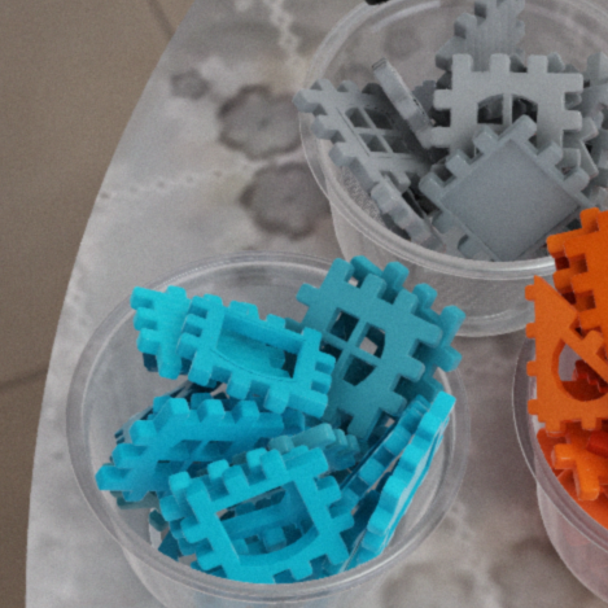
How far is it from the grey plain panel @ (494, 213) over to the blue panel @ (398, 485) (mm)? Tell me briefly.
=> approx 140 mm
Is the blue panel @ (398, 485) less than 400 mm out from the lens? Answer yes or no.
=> No.
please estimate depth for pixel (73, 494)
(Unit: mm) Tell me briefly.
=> Close to 1028 mm.
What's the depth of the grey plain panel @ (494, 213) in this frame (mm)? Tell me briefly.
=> 1003 mm or so.
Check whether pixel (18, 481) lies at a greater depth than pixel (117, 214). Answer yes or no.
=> Yes.
